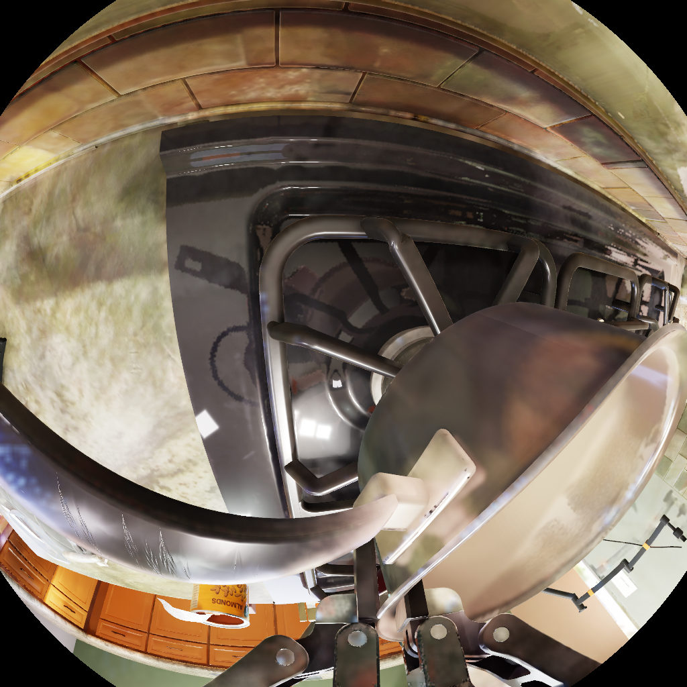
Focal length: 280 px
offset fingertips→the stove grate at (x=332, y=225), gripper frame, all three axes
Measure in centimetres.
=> 2.1 cm left, 11.7 cm up and 9.5 cm forward.
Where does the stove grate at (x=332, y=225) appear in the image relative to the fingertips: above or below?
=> Above.
